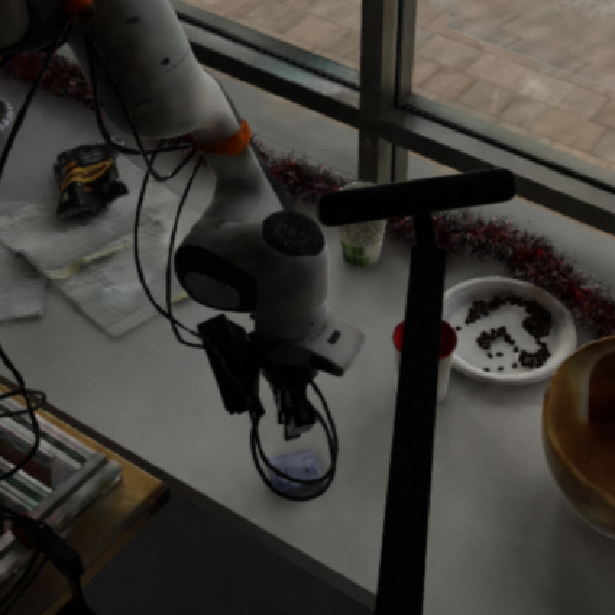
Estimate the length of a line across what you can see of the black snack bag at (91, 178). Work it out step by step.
Real size ≈ 10.2 cm
Endpoints: (58, 187), (118, 172)
Apparent size = √((118 - 58)² + (187 - 172)²) = 62 px
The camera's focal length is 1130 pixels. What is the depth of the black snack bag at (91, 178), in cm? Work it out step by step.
Distance = focal length · real size / apparent size = 1130 · 10.2 / 62 = 185.9 cm
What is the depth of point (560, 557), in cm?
143.3
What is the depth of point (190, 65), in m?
1.150
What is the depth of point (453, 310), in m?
1.736
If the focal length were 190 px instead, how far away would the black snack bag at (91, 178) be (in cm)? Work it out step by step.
Distance = focal length · real size / apparent size = 190 · 10.2 / 62 = 31.3 cm
